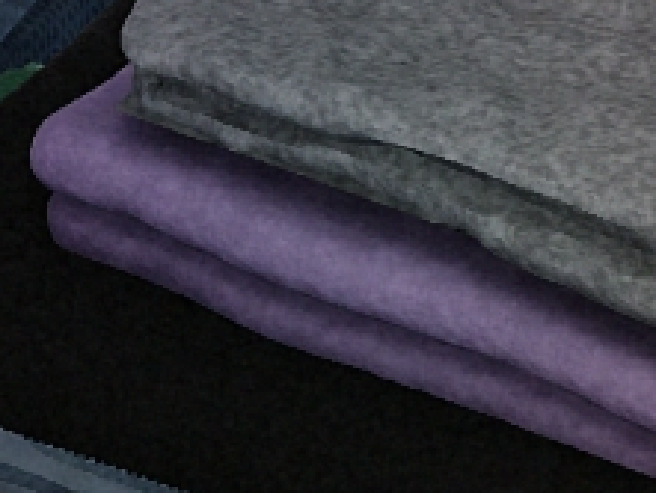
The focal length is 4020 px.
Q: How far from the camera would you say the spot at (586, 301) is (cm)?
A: around 59.4 centimetres
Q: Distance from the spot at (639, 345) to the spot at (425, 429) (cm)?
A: around 3.4 centimetres
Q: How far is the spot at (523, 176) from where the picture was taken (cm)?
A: around 58.0 centimetres
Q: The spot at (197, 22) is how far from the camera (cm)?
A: around 61.1 centimetres
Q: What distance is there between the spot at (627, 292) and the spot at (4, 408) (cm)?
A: around 9.3 centimetres
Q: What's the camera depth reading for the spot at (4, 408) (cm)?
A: around 58.7 centimetres
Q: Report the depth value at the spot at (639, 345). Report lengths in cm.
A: around 58.4 centimetres
